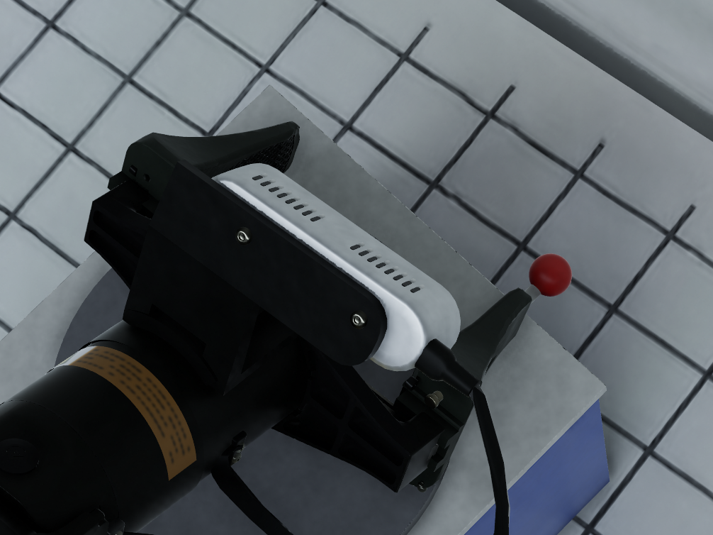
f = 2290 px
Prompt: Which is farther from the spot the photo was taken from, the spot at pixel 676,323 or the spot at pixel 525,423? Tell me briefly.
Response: Probably the spot at pixel 676,323.

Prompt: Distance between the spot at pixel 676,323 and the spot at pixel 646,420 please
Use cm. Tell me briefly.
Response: Roughly 4.3 centimeters.

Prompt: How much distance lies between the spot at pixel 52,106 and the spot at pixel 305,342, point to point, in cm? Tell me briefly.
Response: Roughly 31.1 centimeters in a straight line.

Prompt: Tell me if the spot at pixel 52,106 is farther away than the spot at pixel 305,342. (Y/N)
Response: Y

